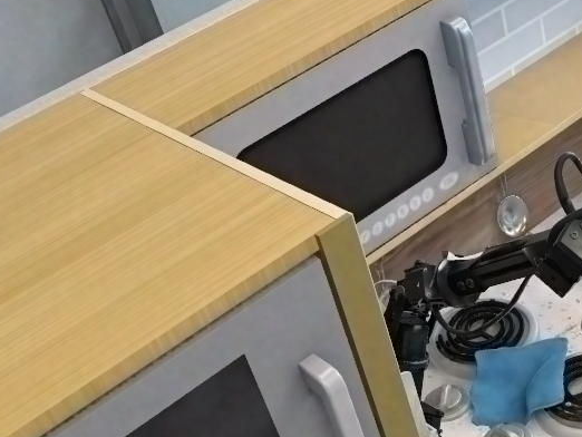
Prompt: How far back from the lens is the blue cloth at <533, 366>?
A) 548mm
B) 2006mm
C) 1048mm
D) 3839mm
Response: C) 1048mm

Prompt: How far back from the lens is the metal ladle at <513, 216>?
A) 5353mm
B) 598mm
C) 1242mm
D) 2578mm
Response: C) 1242mm

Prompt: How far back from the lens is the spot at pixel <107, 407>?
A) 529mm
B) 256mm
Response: A) 529mm

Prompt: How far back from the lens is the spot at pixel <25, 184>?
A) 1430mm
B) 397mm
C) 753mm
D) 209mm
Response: C) 753mm

